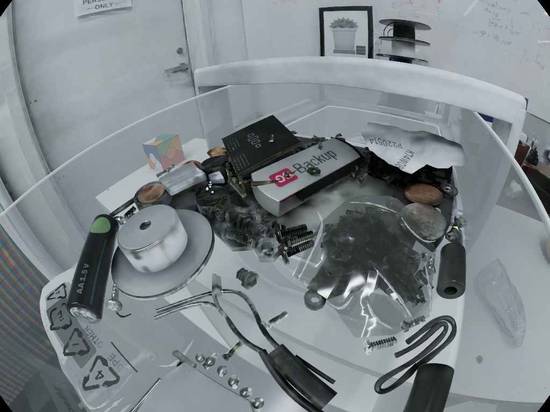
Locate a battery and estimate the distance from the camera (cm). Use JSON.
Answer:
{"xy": [91, 281], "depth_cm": 5.9}

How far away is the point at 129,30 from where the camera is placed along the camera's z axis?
695 millimetres

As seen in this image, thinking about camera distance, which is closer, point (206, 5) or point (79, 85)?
point (79, 85)

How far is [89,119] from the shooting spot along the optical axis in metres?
0.730

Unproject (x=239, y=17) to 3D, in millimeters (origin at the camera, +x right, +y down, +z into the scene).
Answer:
(-213, -1128, 1040)

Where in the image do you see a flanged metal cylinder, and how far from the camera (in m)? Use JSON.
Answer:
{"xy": [168, 255], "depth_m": 0.070}

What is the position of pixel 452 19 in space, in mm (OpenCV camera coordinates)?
(742, -781, 522)

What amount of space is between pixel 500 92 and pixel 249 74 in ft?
0.341

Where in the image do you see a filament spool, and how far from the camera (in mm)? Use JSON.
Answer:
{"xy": [407, 46], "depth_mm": 568}

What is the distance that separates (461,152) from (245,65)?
0.343 ft

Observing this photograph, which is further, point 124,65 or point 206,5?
point 206,5

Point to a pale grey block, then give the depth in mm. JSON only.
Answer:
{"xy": [193, 175], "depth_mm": 103}

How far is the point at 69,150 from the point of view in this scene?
0.692 meters

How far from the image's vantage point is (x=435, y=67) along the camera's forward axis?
0.702m

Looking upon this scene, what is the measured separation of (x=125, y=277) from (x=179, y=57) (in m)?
1.315

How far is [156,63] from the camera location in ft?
2.931

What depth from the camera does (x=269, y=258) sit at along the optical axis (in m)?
0.075

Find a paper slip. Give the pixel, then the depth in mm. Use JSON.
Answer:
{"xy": [404, 155], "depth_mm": 84}

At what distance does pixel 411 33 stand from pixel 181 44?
1099 mm

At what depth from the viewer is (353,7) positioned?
73.4cm

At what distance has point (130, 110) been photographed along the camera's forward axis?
89.0cm

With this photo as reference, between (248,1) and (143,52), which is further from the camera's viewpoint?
(248,1)
